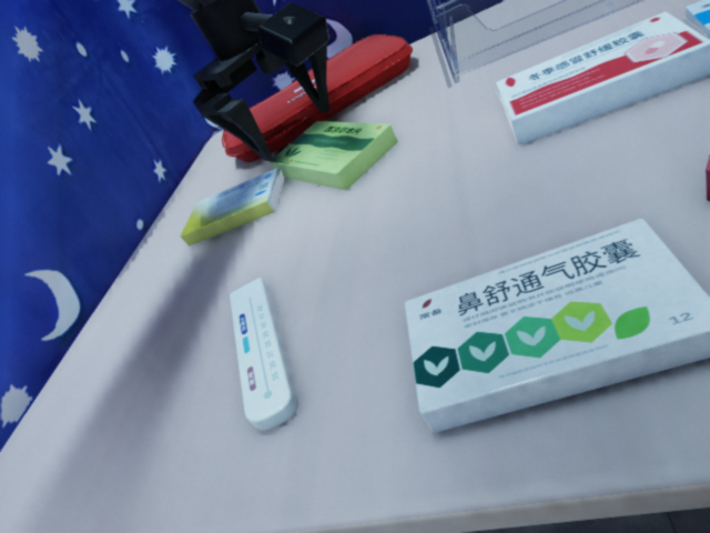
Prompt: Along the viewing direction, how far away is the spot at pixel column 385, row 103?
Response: 55 cm

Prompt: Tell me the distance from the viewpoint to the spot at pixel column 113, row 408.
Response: 37 cm

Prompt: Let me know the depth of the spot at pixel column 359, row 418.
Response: 26 cm

